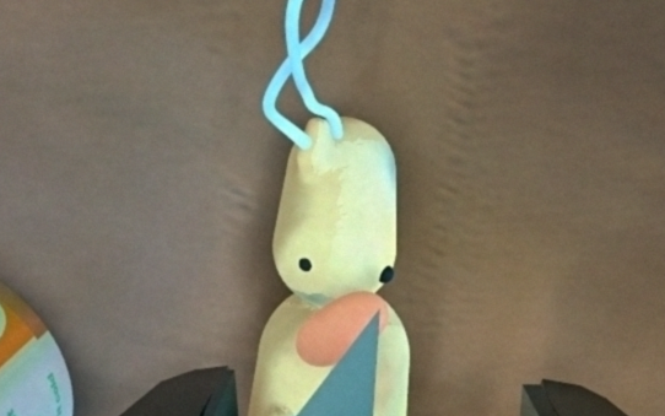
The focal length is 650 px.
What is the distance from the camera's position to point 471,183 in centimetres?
12.4

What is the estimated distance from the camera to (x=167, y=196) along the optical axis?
129 mm

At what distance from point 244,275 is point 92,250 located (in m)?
0.030

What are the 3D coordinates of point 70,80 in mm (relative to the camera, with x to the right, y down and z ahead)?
(-48, -23, 124)

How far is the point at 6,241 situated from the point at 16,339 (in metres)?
0.020

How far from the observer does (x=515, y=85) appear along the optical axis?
11.8 cm

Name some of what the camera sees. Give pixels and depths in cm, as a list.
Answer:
- small cream toy (342, 187): 10.4 cm

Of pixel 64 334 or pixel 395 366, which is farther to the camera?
pixel 64 334

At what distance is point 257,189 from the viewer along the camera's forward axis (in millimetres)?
127

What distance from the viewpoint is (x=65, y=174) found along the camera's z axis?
129 mm

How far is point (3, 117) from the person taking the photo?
0.416 ft

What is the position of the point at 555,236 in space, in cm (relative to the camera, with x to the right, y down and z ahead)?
(4.4, 0.6, 12.5)

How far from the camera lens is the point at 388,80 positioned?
119 millimetres

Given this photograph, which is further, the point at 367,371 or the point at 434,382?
the point at 434,382

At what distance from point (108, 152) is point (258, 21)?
0.038m

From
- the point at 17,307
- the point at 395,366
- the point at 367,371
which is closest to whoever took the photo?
the point at 367,371

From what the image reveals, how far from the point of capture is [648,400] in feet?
0.440

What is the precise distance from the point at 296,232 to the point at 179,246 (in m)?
0.038
